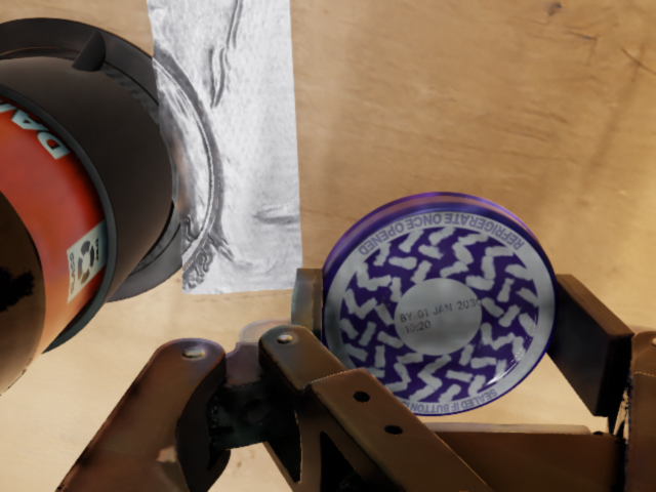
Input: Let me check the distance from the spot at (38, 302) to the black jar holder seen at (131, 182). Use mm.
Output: Looks like 54 mm.
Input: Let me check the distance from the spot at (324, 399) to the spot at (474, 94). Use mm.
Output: Looks like 147 mm.
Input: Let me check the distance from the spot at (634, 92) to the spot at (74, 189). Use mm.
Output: Looks like 189 mm.
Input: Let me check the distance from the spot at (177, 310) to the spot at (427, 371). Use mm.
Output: Looks like 114 mm.
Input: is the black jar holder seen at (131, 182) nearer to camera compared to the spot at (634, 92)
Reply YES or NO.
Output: YES
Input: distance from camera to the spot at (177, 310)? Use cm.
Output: Maybe 23.4 cm.
